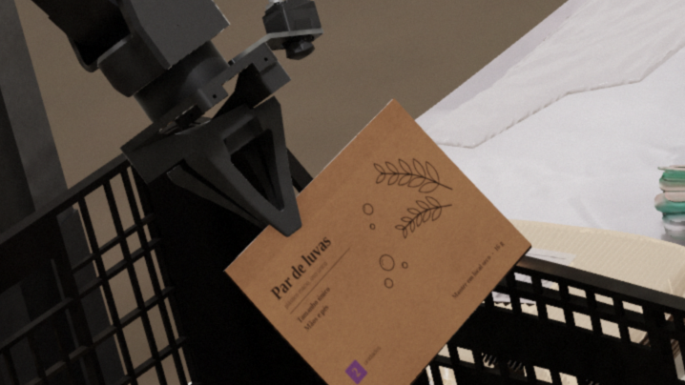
depth at pixel x=170, y=276 - 9.3 ft
distance the flat brown cardboard rectangle at x=414, y=273 to pixel x=170, y=276 - 1.1 ft
pixel x=364, y=214 distance from viewpoint - 8.3 ft
depth of the flat brown cardboard rectangle at x=414, y=273 - 8.3 ft
pixel x=377, y=162 distance to camera - 8.4 ft
camera range to pixel x=413, y=352 - 8.3 ft
pixel x=567, y=289 z-depth - 8.6 ft
pixel x=342, y=348 depth value - 8.2 ft
